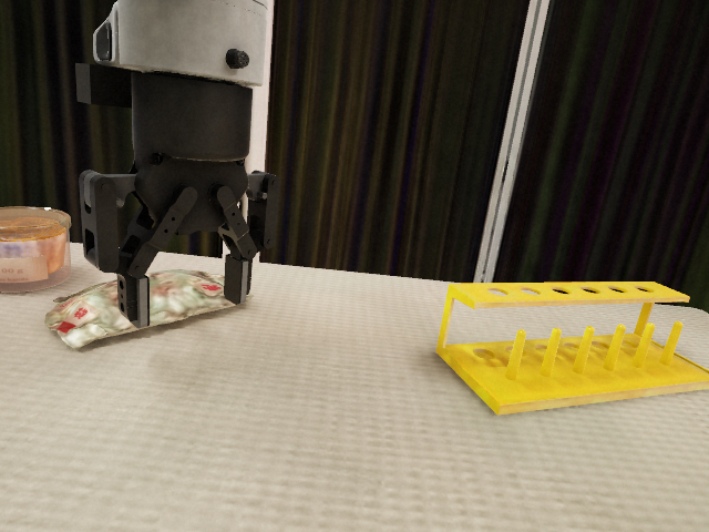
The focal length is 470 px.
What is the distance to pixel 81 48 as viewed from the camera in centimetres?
70.2

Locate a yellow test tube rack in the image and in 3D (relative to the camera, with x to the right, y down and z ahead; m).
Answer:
[527, 378], at (0.135, 0.088, 0.369)

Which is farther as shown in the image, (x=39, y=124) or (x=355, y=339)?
(x=39, y=124)

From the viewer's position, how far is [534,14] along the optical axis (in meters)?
0.86

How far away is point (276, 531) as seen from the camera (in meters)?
0.22

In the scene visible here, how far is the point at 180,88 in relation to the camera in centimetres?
27.6

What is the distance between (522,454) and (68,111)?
2.572 ft

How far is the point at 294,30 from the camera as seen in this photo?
702 millimetres

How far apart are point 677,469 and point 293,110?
2.135ft

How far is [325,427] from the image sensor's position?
0.29 m

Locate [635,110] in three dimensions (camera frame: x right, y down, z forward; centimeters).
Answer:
(48.3, -26.8, 81.3)

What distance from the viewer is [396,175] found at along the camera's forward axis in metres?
0.86

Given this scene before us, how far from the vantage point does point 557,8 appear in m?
0.84

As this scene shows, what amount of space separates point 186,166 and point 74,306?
0.523ft

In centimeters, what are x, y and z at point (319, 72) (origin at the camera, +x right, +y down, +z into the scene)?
(-5.4, -30.1, 73.7)

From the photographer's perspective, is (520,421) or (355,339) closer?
(520,421)

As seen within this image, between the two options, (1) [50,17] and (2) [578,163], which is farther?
(2) [578,163]

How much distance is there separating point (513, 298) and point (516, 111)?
0.66 m

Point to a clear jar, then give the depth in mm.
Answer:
[29,259], 415 mm
